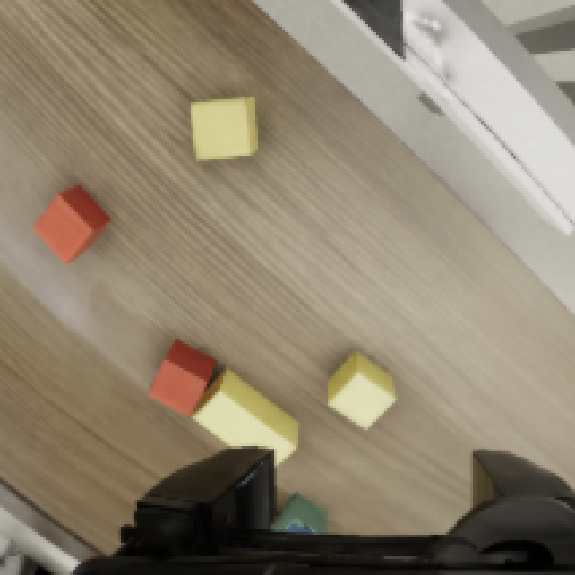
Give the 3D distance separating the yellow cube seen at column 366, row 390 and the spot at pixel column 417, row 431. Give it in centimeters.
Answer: about 6.8 cm
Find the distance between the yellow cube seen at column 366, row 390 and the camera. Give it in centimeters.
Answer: about 30.0 cm
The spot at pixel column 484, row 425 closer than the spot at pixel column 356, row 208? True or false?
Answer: false
